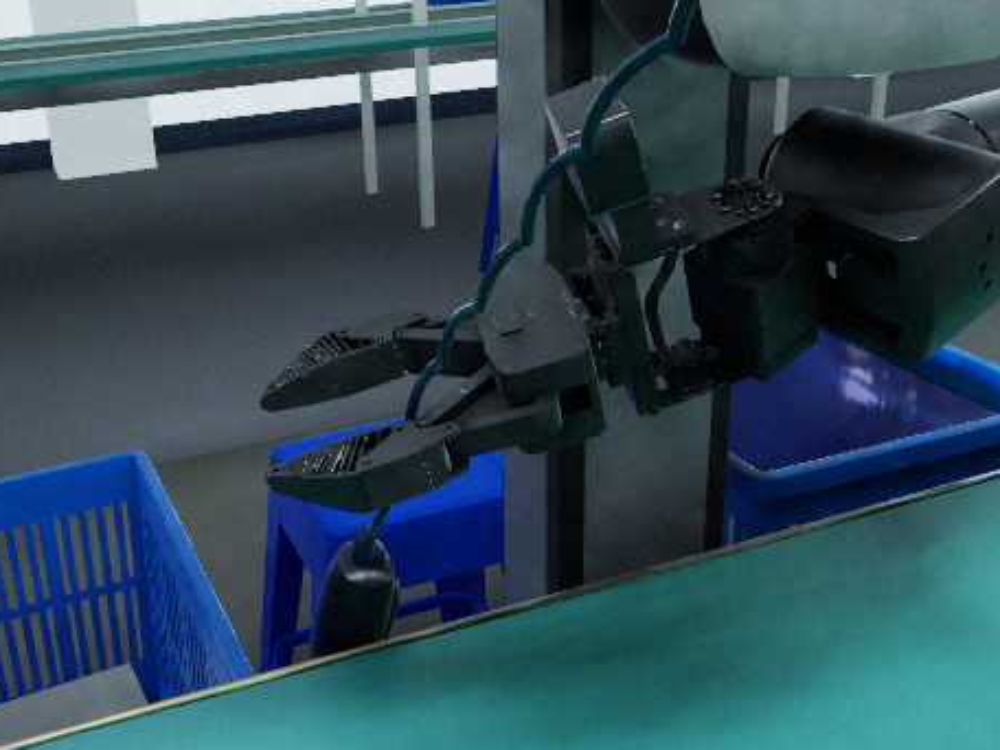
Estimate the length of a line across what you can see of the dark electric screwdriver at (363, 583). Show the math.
Physical span ≈ 6.4 cm
Edges: (344, 651), (376, 539)
Span in the image = √((376 - 344)² + (651 - 539)²) = 116 px
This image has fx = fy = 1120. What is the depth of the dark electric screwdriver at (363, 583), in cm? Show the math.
Distance = focal length · physical span / span in the image = 1120 · 6.4 / 116 = 61.8 cm
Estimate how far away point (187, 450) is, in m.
2.441
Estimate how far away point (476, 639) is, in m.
0.635
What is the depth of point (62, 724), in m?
1.440
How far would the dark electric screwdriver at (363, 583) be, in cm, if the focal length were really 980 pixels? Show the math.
Distance = focal length · physical span / span in the image = 980 · 6.4 / 116 = 54.1 cm
